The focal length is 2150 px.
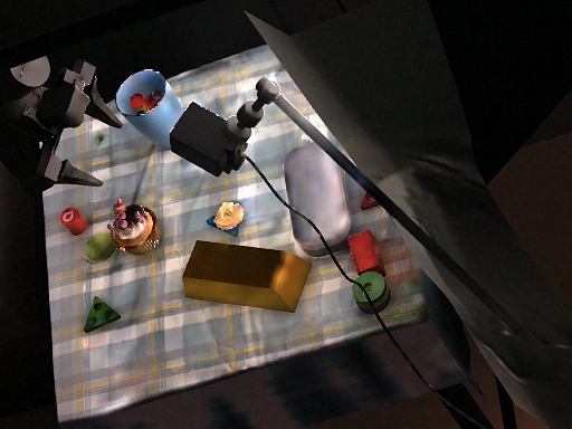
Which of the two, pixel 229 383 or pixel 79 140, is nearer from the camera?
pixel 229 383

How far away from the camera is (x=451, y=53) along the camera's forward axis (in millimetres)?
2750

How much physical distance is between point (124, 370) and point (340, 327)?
0.992 ft

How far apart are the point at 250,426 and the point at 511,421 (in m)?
0.541

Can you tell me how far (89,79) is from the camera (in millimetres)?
2829

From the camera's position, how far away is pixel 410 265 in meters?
2.733

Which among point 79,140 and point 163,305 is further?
point 79,140

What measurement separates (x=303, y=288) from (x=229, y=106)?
337mm

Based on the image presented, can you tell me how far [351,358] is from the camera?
2.744m

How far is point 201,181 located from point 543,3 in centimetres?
56.5

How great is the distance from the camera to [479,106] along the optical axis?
8.776 ft

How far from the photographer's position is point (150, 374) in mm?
2800

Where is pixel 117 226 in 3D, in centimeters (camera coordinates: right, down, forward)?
(-22.5, 1.6, 288.1)

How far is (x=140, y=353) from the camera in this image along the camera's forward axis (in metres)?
2.824

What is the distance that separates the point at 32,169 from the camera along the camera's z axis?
2.774m

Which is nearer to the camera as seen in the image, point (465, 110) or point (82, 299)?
point (465, 110)

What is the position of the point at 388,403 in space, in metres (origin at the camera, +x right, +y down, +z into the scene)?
(0.135, 0.250, 2.838)
